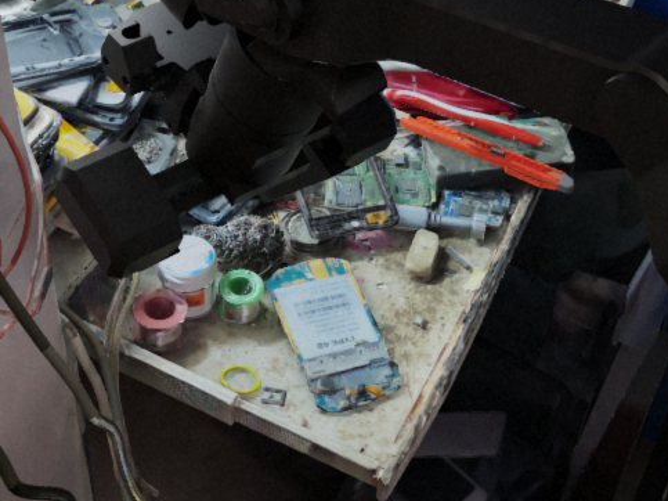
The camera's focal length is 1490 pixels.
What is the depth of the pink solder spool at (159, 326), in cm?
96.3
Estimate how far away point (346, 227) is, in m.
1.014
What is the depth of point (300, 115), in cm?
70.9
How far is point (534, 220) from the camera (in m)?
1.522
